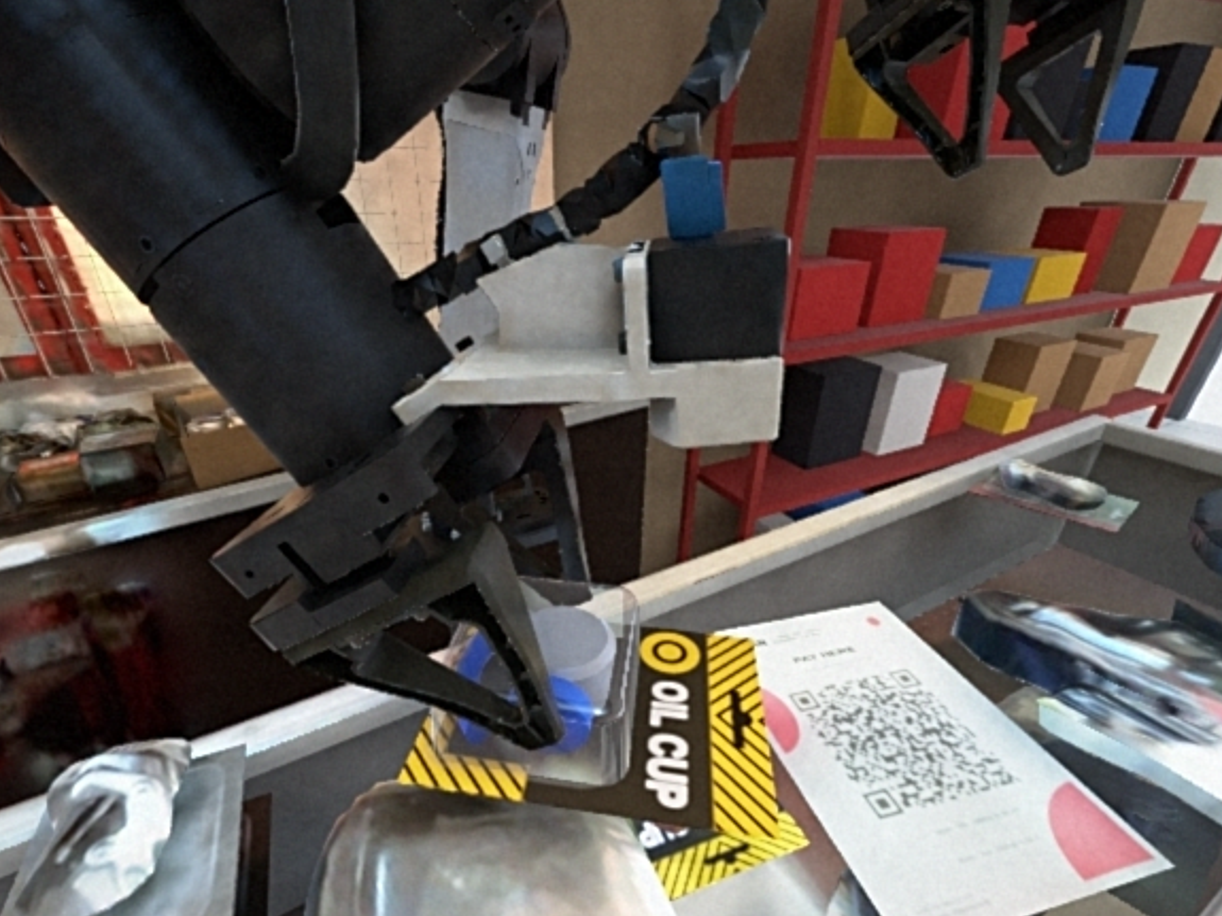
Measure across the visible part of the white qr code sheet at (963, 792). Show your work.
Real span ≈ 21.8 cm
Endpoints: (844, 608), (1040, 911)
Apparent span = √((1040 - 844)² + (911 - 608)²) = 361 px
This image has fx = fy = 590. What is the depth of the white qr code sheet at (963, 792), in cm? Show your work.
Distance from the camera = focal length × real span / apparent span = 590 × 21.8 / 361 = 35.6 cm
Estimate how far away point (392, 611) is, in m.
0.135
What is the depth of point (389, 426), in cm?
14.6
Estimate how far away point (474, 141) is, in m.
0.377
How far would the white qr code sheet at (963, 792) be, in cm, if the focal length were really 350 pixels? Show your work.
Distance from the camera = focal length × real span / apparent span = 350 × 21.8 / 361 = 21.1 cm
